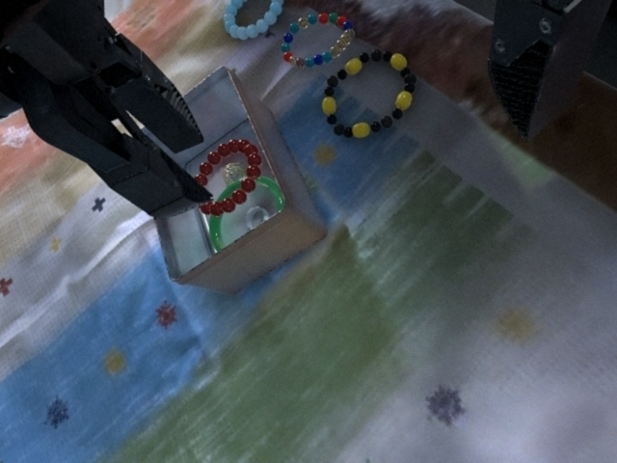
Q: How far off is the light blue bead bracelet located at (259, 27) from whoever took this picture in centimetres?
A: Approximately 42.5 centimetres
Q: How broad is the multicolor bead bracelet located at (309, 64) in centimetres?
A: Approximately 7.1 centimetres
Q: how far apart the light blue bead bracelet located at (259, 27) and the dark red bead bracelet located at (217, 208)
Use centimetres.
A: Approximately 19.8 centimetres
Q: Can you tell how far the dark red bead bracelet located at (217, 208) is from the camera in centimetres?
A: Approximately 36.0 centimetres
